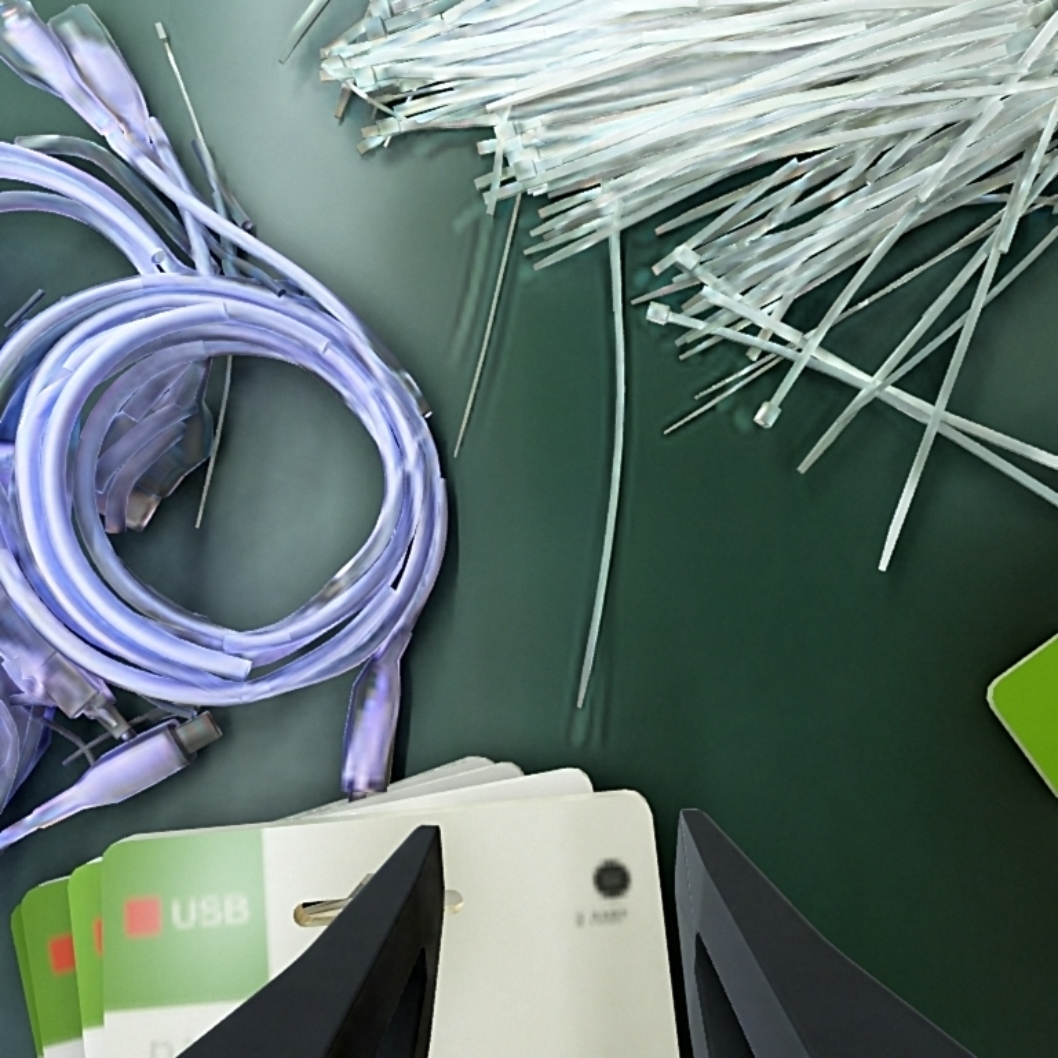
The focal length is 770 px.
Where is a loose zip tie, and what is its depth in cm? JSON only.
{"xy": [597, 624], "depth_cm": 16.1}
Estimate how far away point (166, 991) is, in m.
0.140
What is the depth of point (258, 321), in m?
0.153
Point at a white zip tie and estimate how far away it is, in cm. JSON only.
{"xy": [634, 59], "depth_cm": 16.5}
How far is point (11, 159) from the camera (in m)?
0.156
